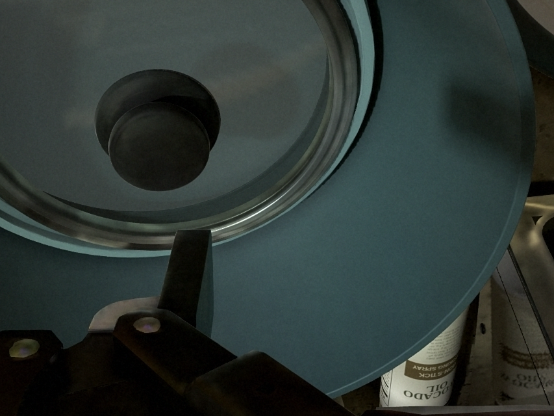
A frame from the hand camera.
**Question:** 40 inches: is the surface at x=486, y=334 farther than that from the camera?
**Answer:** no

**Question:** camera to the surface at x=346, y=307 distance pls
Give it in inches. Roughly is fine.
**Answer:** approximately 15 inches

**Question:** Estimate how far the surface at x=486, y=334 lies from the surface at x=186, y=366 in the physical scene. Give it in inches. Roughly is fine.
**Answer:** approximately 15 inches

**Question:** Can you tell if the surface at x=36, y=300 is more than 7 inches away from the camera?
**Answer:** yes

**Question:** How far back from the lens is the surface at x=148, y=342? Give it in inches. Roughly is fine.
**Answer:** approximately 4 inches

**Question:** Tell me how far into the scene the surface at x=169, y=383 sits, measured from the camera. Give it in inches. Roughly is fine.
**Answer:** approximately 4 inches

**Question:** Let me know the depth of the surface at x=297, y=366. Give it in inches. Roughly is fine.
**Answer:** approximately 15 inches

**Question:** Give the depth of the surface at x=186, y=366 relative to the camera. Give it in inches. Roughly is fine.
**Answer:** approximately 4 inches

